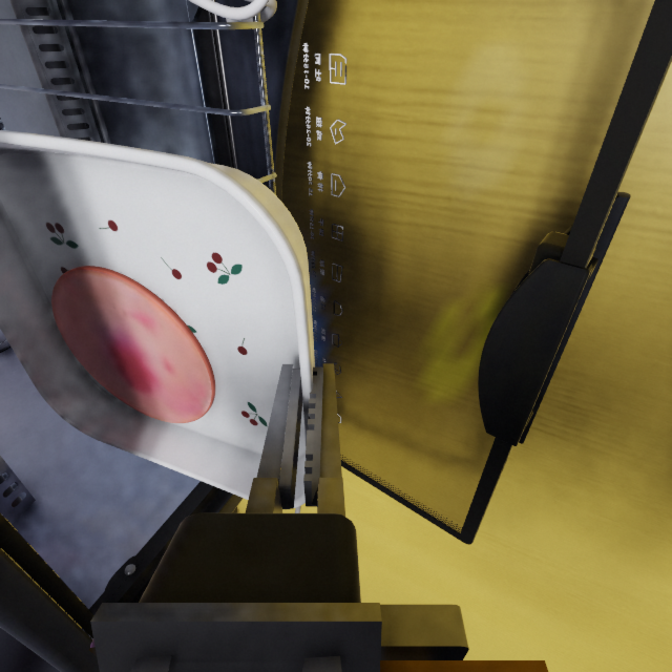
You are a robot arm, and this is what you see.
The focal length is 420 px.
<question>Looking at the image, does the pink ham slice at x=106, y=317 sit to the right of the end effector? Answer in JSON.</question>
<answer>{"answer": false}</answer>
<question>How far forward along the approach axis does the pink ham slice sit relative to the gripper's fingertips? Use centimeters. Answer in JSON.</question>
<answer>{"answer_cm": 3.9}</answer>
